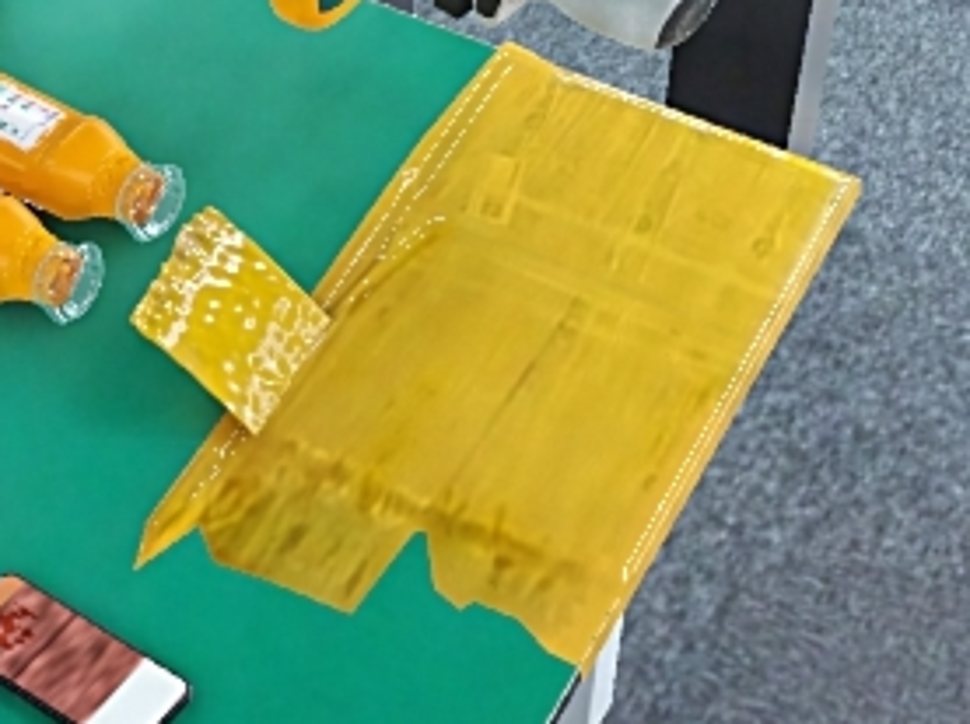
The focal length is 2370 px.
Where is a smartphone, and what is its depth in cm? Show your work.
Location: (96, 690)
Opposite edges: (38, 709), (95, 623)
Size in pixels = √((95 − 38)² + (709 − 623)²) = 103 px
True size ≈ 6.9 cm
Distance = focal length × true size / size in pixels = 2370 × 6.9 / 103 = 158.8 cm
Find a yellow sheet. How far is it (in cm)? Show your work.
Location: (513, 271)
Opposite edges: (323, 276), (694, 486)
Size in pixels = √((694 − 323)² + (486 − 276)²) = 426 px
True size ≈ 33.7 cm
Distance = focal length × true size / size in pixels = 2370 × 33.7 / 426 = 187.5 cm
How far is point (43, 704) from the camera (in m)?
1.52
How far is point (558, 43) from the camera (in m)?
3.12
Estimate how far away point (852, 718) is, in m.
2.38
